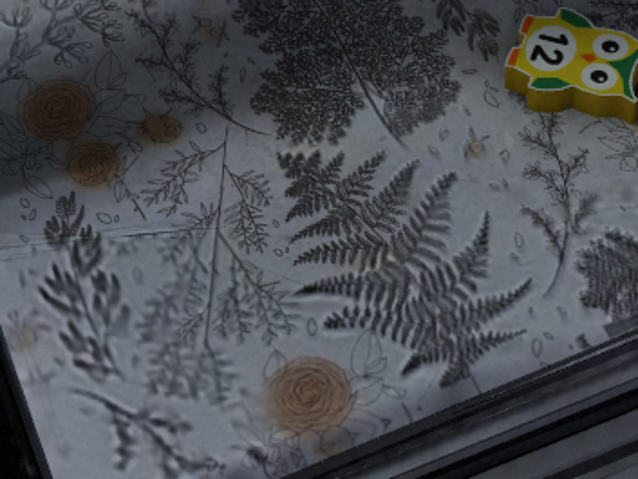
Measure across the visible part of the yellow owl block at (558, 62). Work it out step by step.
True size ≈ 6.5 cm
Edges: (514, 47), (634, 89)
Apparent size = sqrt((634 - 514)^2 + (89 - 47)^2) = 127 px
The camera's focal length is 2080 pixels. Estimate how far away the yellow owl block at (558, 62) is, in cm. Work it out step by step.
Distance from the camera = focal length * true size / apparent size = 2080 * 6.5 / 127 = 106.5 cm
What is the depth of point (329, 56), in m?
1.087
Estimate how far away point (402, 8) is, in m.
1.103
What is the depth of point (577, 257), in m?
1.001
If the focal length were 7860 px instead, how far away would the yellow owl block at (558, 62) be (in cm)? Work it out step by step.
Distance from the camera = focal length * true size / apparent size = 7860 * 6.5 / 127 = 402.3 cm
